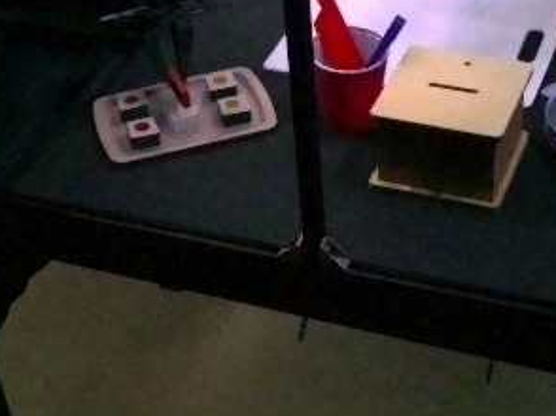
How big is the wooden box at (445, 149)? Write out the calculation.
Actual span ≈ 18.3 cm
Edge pixels: (437, 204), (460, 53)
Span in the image = √((460 - 437)² + (204 - 53)²) = 153 px
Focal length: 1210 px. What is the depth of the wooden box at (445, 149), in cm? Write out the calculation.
Depth = focal length · actual span / span in the image = 1210 · 18.3 / 153 = 144.7 cm
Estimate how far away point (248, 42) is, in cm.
170.6
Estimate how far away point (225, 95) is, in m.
1.584
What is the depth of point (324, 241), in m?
1.283
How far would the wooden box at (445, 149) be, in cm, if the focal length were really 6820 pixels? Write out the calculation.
Depth = focal length · actual span / span in the image = 6820 · 18.3 / 153 = 815.7 cm
